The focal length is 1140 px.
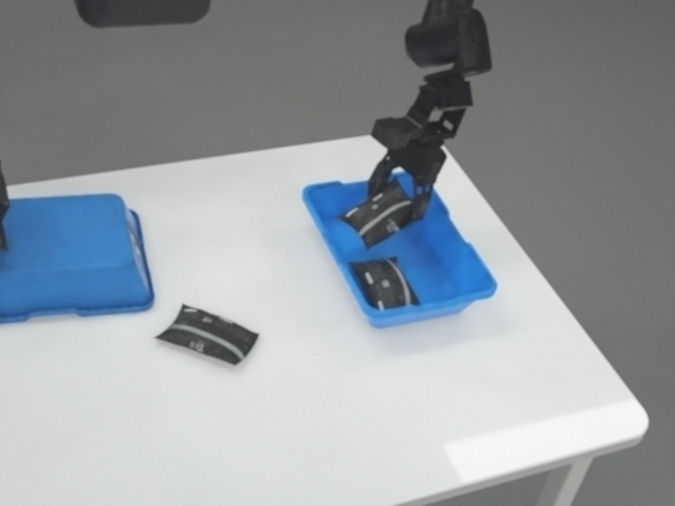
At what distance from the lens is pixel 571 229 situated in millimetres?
3278

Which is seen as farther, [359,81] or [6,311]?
[359,81]

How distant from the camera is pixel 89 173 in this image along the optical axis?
3.155 m

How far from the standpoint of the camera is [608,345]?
295.1 centimetres

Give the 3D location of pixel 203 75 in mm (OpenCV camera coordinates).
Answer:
(-421, -556, 3576)

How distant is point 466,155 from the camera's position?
11.371 feet

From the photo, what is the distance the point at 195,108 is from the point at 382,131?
1761 mm

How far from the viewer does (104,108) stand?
3.381m

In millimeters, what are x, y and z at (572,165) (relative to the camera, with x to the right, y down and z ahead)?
(725, -270, 3508)

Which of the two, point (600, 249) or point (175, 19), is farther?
point (600, 249)

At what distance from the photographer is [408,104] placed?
3624mm

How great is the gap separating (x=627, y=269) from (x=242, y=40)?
57.74 inches

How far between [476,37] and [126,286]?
676 mm

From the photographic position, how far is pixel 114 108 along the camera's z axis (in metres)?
3.388

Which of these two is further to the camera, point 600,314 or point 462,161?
point 462,161

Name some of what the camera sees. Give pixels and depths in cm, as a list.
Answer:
- black packet (392, 201): 192.8 cm

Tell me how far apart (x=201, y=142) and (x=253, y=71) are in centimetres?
42.0

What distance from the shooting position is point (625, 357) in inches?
115.22
